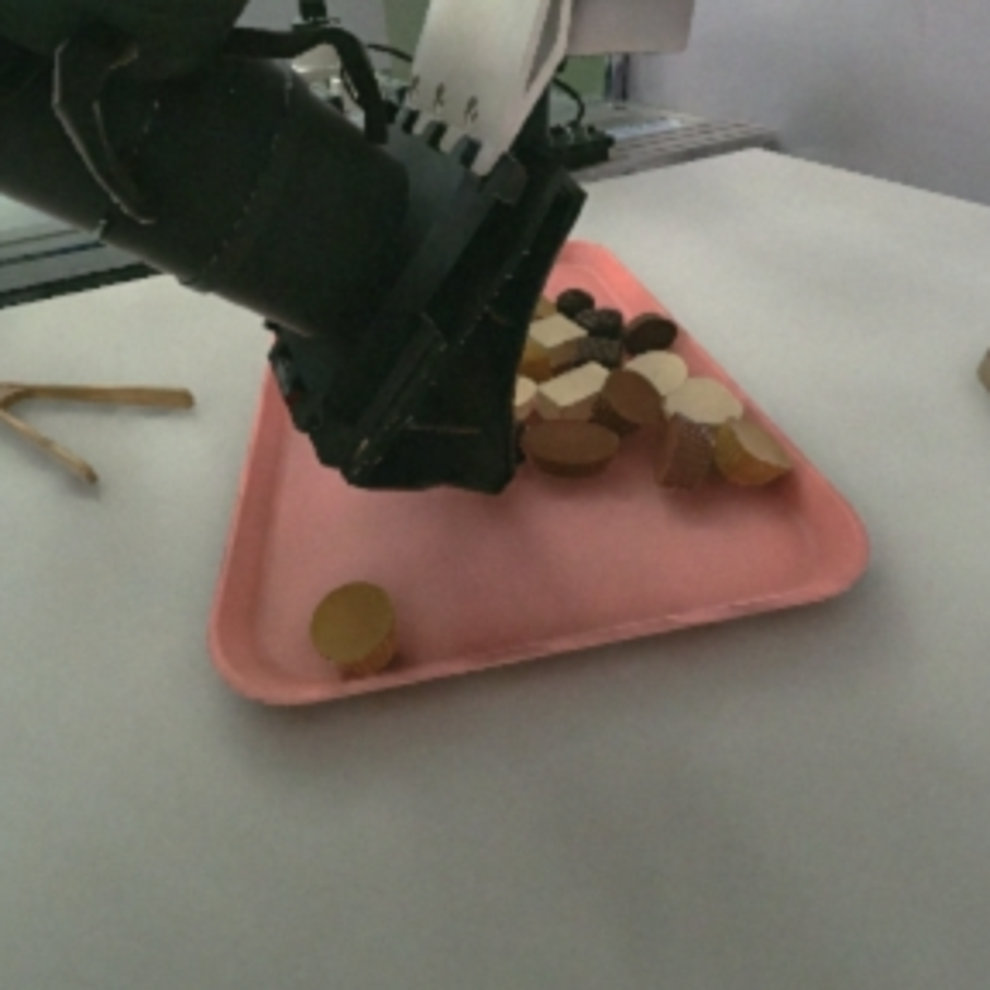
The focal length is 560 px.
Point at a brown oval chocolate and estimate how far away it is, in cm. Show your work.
Pixel: (565, 445)
Edge pixels: (522, 448), (617, 448)
Span in the image = 617 - 522 = 95 px
True span ≈ 3.9 cm
Depth = focal length × true span / span in the image = 560 × 3.9 / 95 = 23.0 cm
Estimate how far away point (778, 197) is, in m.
0.49
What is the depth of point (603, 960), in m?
0.12
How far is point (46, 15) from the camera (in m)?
0.07
